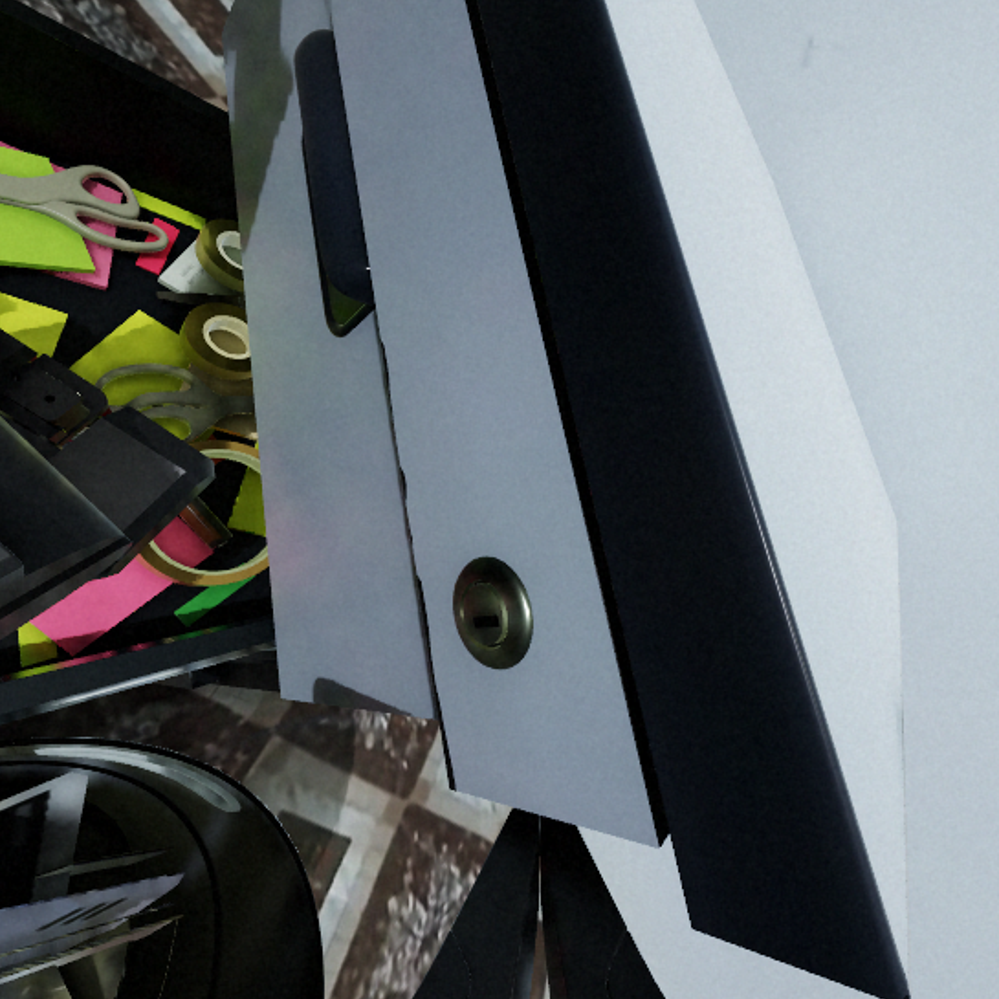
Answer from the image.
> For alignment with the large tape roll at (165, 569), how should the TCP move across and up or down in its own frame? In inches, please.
8.5 left, 0.8 down
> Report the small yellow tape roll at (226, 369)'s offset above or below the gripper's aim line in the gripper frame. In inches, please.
3.5 up
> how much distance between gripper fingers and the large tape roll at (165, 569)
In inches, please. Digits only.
10.4
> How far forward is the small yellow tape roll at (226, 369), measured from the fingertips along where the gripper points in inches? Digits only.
8.9
